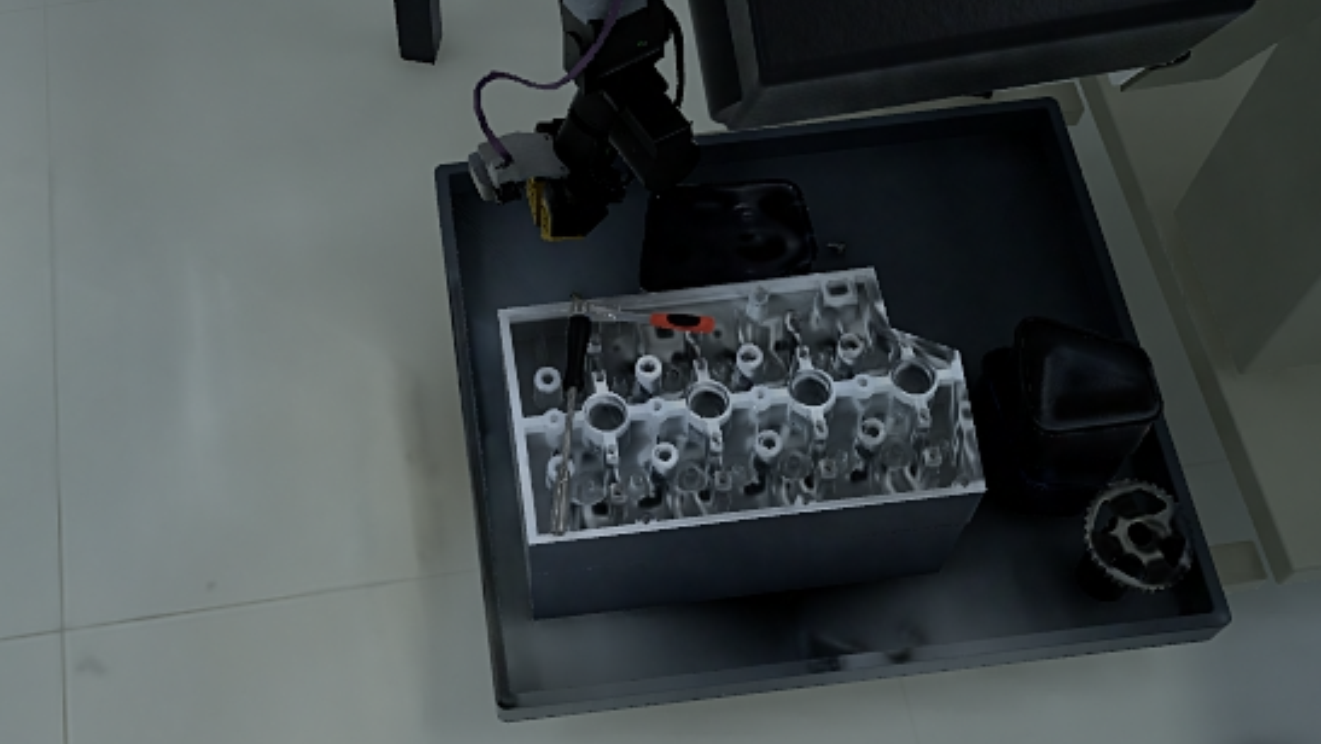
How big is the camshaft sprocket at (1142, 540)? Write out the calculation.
Real size ≈ 9.9 cm
Endpoints: (1106, 487), (1171, 584)
Apparent size = sqrt((1171 - 1106)^2 + (584 - 487)^2) = 117 px
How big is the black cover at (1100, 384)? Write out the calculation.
Real size ≈ 12.8 cm
Endpoints: (1007, 396), (1156, 377)
Apparent size = sqrt((1156 - 1007)^2 + (396 - 377)^2) = 150 px
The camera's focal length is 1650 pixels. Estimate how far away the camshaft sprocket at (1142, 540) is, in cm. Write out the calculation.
Distance = focal length * real size / apparent size = 1650 * 9.9 / 117 = 139.6 cm
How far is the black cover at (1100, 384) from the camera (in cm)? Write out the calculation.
Distance = focal length * real size / apparent size = 1650 * 12.8 / 150 = 140.8 cm
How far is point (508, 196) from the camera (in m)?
1.473
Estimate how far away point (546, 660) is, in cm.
151.3
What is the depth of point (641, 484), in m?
1.430
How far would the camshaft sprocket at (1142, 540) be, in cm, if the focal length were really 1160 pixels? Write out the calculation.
Distance = focal length * real size / apparent size = 1160 * 9.9 / 117 = 98.2 cm
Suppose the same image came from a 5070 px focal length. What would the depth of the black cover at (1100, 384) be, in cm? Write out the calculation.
Distance = focal length * real size / apparent size = 5070 * 12.8 / 150 = 432.6 cm
